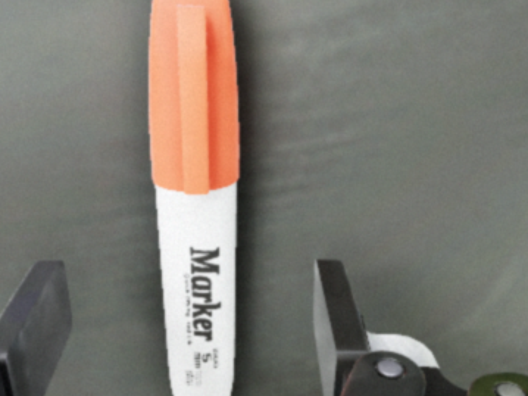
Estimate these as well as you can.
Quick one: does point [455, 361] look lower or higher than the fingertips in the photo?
lower
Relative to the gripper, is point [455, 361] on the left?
no
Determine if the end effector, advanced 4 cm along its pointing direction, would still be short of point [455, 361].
no
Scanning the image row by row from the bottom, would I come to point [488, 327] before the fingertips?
yes
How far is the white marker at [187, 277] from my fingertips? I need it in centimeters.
0.8 cm
